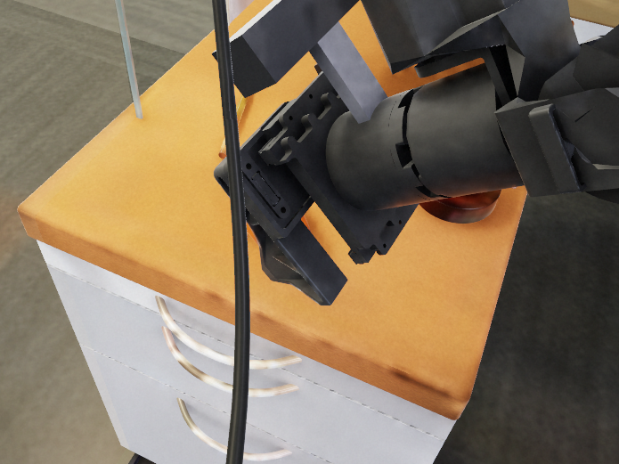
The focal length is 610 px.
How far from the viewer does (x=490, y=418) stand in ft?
3.307

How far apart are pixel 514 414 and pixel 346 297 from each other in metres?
0.676

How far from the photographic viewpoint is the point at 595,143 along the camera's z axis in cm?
19.8

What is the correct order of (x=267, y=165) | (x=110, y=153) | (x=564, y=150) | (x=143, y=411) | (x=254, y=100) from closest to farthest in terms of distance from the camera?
1. (x=564, y=150)
2. (x=267, y=165)
3. (x=110, y=153)
4. (x=254, y=100)
5. (x=143, y=411)

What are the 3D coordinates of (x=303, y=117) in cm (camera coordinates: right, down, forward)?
(-0.3, -6.1, 31.6)

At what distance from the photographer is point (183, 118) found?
1.963ft

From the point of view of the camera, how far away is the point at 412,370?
1.417 feet

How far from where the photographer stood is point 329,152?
1.037 ft

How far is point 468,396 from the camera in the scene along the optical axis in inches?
16.66

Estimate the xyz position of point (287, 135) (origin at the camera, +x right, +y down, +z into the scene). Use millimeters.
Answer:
(-12, -50, 310)

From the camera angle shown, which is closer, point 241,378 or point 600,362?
point 241,378

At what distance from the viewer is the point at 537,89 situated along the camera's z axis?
0.227 meters

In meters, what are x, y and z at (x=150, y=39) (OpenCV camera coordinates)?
(-0.447, -0.542, 1.682)

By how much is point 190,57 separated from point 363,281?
34.9 centimetres

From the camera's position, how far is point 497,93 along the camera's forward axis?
9.49 inches

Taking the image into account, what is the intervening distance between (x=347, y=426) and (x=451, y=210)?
0.211 metres

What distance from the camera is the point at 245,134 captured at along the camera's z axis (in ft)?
1.929

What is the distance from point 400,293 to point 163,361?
27.5 cm

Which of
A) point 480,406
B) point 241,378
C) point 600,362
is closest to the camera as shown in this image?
point 241,378

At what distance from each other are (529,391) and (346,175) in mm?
869

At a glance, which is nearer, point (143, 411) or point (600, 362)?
point (143, 411)

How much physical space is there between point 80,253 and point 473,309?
1.069 feet

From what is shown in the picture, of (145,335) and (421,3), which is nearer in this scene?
(421,3)
